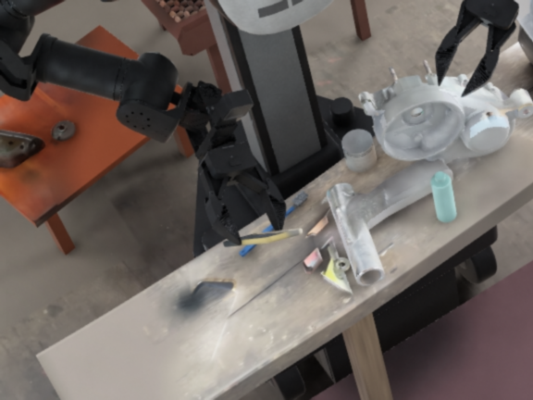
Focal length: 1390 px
Prompt: Is the grey motorcycle piston at (359, 143) more than 0.4 ft wide, edge to edge? Reply YES or NO.
Response: NO

Prompt: Which object, the grey motorcycle piston at (359, 143) or the yellow rounded slab at (287, 233), has more distance to the camera? Reply in plain English.
Response: From the camera's viewpoint, the farther of the grey motorcycle piston at (359, 143) and the yellow rounded slab at (287, 233) is the grey motorcycle piston.

